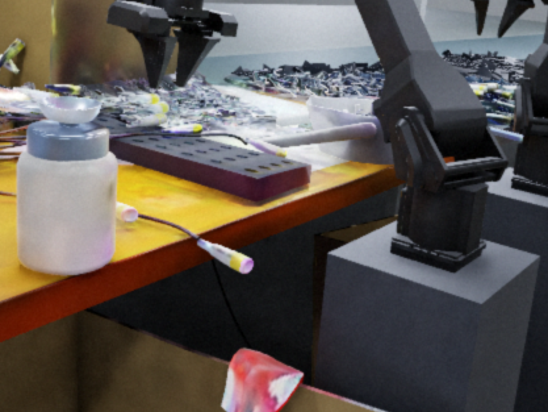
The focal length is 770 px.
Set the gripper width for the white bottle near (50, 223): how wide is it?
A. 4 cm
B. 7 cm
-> B. 7 cm
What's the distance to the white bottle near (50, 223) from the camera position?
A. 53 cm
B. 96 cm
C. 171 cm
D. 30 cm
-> A. 53 cm
